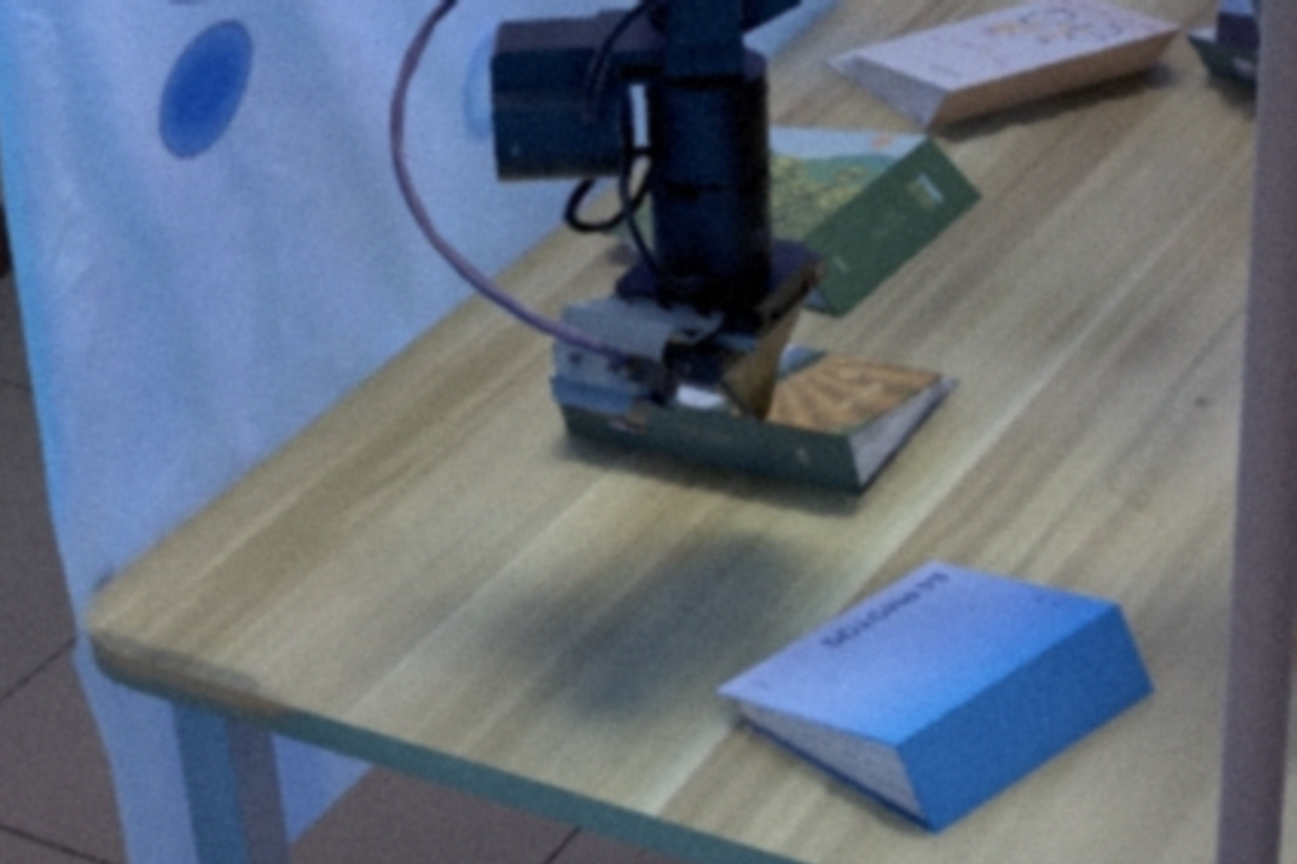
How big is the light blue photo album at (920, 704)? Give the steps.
True size ≈ 15.8 cm
Edge pixels: (818, 766), (1098, 598)
Apparent size = √((1098 - 818)² + (766 - 598)²) = 327 px
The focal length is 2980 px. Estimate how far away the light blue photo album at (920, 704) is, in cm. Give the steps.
Distance from the camera = focal length × true size / apparent size = 2980 × 15.8 / 327 = 144.0 cm
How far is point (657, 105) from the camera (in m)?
1.366
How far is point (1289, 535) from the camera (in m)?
0.975
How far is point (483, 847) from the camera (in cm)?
253.1
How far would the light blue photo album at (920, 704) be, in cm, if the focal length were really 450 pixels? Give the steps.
Distance from the camera = focal length × true size / apparent size = 450 × 15.8 / 327 = 21.7 cm
